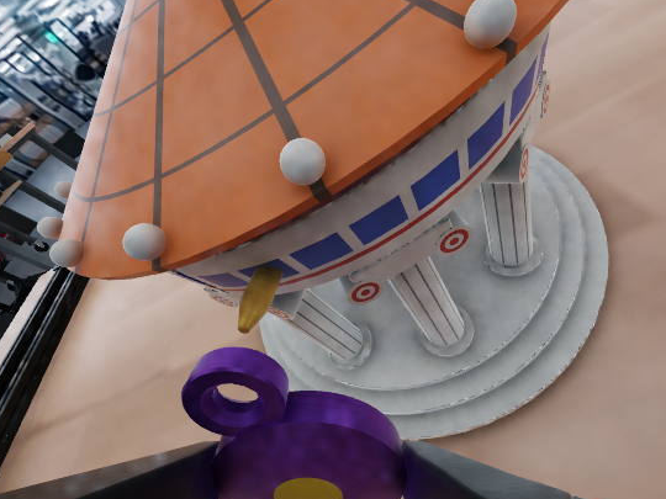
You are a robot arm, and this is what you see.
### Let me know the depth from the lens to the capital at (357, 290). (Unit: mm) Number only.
90

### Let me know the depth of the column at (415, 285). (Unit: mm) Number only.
101

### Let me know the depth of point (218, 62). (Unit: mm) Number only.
60

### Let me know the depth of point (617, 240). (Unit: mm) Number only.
154

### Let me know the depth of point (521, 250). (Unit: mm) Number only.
139

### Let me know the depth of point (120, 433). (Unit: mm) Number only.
254

